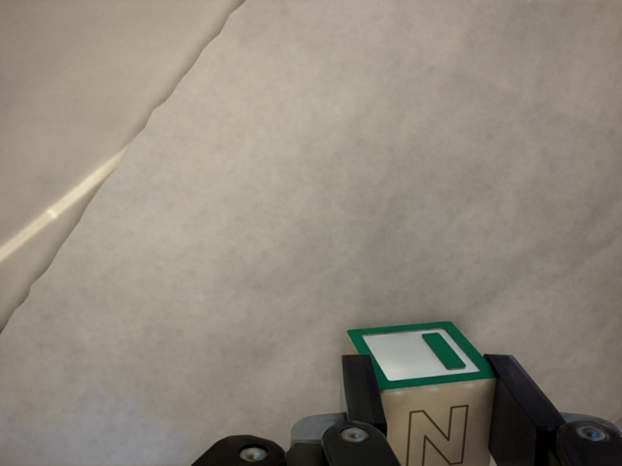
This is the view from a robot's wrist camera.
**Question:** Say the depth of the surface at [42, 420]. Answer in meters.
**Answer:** I'd estimate 0.182 m.

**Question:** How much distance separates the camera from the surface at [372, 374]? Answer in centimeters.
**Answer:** 14.9 cm or so.

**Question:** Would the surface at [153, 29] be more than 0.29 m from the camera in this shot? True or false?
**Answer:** false

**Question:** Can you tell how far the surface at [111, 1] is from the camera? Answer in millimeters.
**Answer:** Looks like 154 mm.

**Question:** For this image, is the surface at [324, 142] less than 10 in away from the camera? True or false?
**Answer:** true

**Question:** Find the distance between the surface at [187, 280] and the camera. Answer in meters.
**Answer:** Approximately 0.180 m.

